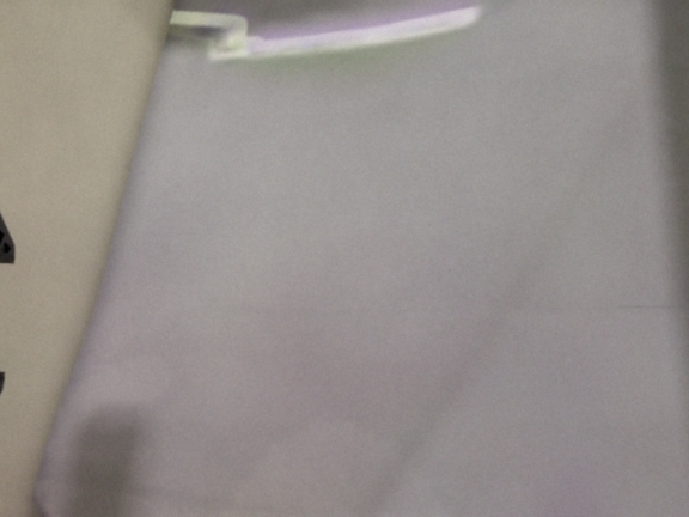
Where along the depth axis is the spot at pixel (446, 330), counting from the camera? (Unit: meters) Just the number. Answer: 0.308
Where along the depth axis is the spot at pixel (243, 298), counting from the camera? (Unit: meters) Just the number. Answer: 0.341
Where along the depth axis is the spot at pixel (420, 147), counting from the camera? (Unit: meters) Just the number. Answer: 0.351
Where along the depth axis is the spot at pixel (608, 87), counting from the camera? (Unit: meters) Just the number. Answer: 0.337
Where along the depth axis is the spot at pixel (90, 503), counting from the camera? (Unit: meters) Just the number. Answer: 0.309
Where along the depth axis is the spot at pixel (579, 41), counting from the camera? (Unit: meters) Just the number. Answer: 0.351
